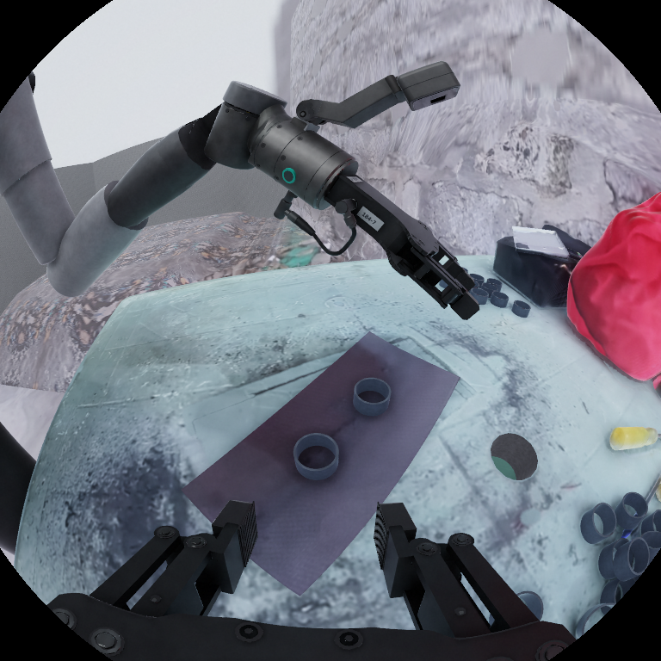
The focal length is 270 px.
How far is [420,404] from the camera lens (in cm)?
21.6

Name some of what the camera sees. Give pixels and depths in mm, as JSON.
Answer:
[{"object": "dark grey ring", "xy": [368, 409], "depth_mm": 202}, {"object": "yellow screwdriver", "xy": [616, 437], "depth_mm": 135}, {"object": "light grey rectangular panel", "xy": [541, 237], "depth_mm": 386}]

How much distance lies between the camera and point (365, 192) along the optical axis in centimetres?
18.6

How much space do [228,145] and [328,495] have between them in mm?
289

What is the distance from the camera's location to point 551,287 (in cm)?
34.3

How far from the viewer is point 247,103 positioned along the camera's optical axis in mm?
168

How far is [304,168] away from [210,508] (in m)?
0.250

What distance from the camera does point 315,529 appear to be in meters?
0.132

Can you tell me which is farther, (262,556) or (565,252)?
(565,252)

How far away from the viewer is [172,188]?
21.5 cm

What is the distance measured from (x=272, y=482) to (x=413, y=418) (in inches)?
4.64

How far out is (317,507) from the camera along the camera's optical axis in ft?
0.475

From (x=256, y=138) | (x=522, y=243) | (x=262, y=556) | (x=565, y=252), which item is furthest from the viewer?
(x=522, y=243)

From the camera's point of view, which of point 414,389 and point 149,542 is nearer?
point 149,542

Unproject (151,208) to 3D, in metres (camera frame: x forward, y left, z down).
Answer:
(0.225, 0.190, -0.129)

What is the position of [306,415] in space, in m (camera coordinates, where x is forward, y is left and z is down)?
(0.206, 0.019, 0.066)

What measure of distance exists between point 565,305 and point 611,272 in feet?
0.565

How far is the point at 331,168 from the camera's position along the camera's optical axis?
18.1 centimetres
